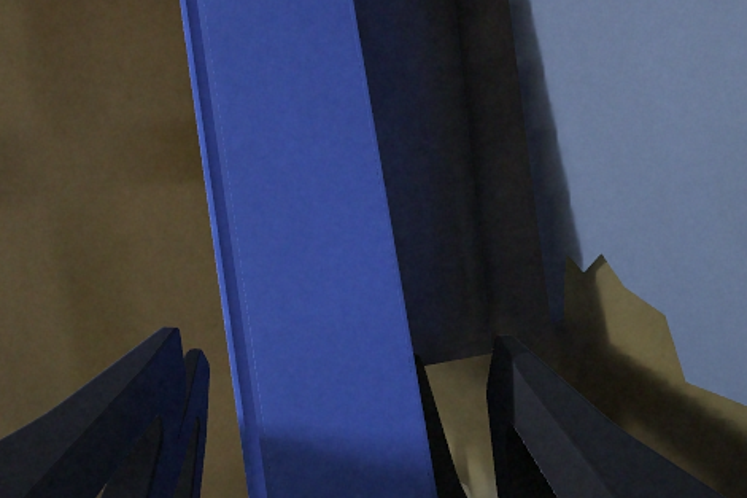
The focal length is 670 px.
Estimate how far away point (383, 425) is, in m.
0.089
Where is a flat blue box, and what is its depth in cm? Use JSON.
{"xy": [278, 48], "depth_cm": 9.4}
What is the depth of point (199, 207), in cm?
44.5
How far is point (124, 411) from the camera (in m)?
0.088
